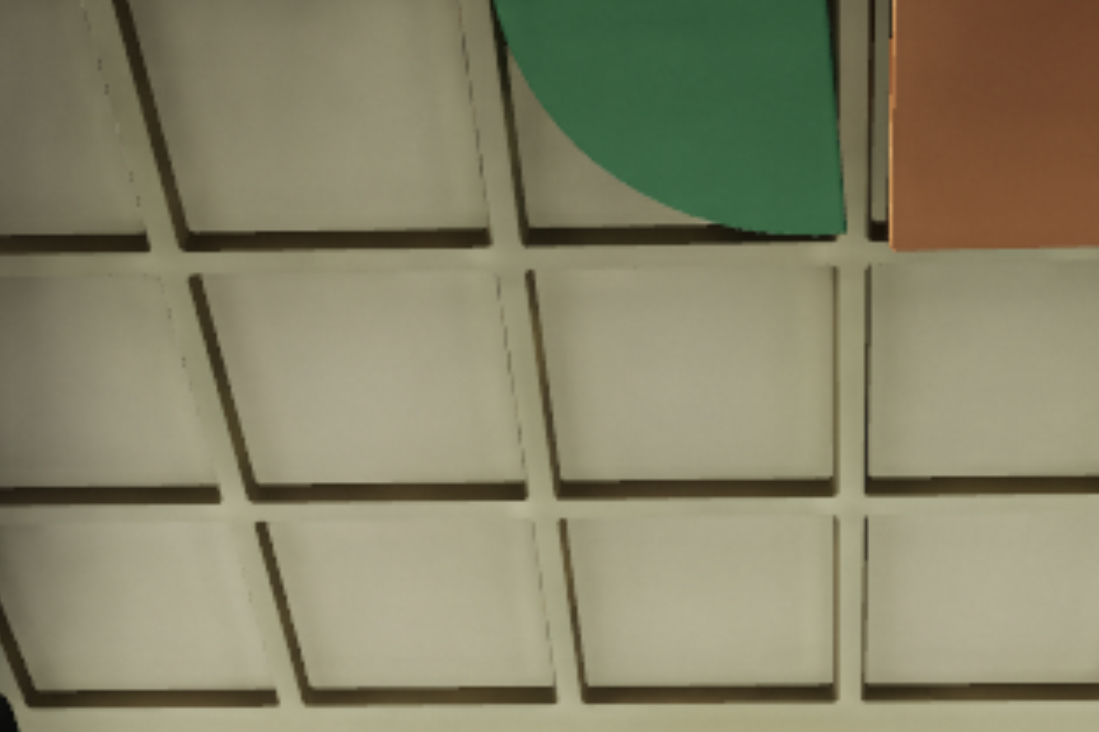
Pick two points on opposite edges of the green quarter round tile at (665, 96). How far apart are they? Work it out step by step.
Actual size ~ 2.4 cm
Opposite edges: (539, 104), (836, 87)
Size in pixels = sqrt((836 - 539)**2 + (104 - 87)**2) = 297 px
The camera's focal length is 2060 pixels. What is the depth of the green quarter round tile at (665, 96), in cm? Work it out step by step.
Distance from the camera = focal length * actual size / size in pixels = 2060 * 2.4 / 297 = 16.6 cm
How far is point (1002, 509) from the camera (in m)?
0.195
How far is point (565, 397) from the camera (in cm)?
19.0
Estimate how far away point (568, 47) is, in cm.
15.9
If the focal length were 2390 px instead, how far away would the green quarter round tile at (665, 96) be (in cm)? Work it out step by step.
Distance from the camera = focal length * actual size / size in pixels = 2390 * 2.4 / 297 = 19.3 cm
